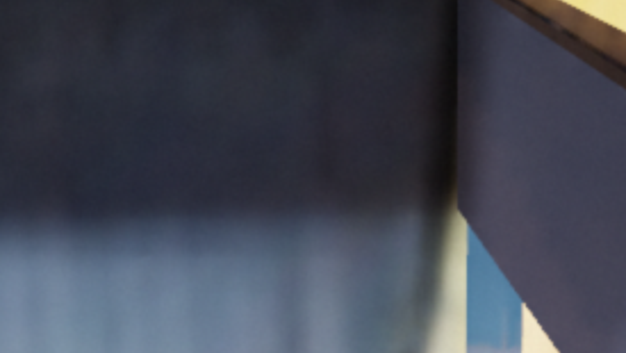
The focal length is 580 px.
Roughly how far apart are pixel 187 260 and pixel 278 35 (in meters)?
0.03

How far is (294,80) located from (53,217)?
0.107 feet

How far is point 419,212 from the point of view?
0.248 ft

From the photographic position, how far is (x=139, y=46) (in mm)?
63

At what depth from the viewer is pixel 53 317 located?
6.5 centimetres

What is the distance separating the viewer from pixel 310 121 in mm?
71

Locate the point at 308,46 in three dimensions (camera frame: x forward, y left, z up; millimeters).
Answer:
(69, 1, 15)

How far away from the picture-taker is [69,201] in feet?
0.21

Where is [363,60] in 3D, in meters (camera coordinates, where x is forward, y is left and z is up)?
(0.071, -0.005, 0.014)

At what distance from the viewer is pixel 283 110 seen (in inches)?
2.73

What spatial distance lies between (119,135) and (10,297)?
2.3 centimetres

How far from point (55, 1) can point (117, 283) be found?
0.03 metres

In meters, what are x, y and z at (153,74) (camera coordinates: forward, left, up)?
(0.064, 0.019, 0.012)

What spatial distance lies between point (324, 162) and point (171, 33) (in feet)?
0.08

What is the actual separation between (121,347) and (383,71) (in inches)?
1.78

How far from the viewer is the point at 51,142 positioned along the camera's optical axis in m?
0.06

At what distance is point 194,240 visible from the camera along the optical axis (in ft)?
0.22

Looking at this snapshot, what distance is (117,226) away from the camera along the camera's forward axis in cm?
6.6
